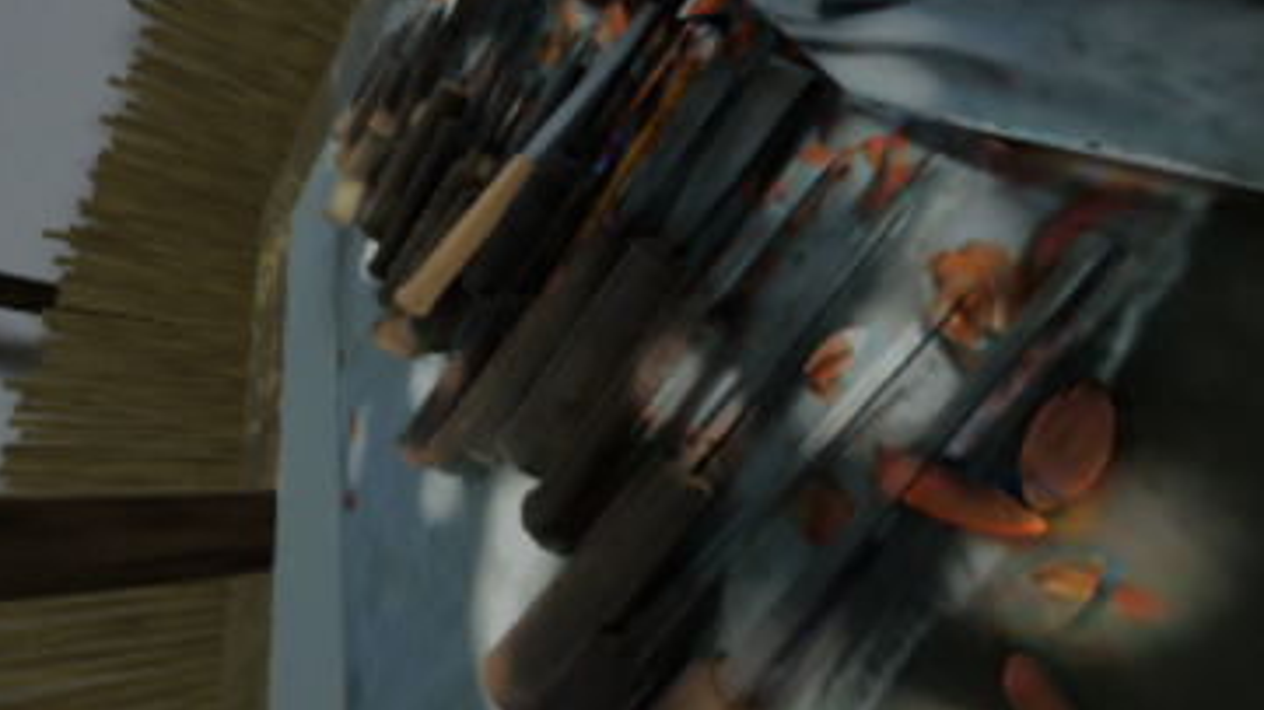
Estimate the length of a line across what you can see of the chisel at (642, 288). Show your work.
True span ≈ 21.2 cm
Edge pixels: (513, 468), (801, 68)
Span in the image = √((801 - 513)² + (468 - 68)²) = 493 px
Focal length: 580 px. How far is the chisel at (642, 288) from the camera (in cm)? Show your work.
Depth = focal length × true span / span in the image = 580 × 21.2 / 493 = 24.9 cm
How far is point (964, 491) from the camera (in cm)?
16.2
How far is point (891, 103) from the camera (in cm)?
18.1
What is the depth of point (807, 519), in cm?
19.5
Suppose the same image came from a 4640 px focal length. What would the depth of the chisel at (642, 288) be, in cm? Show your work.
Depth = focal length × true span / span in the image = 4640 × 21.2 / 493 = 199.5 cm
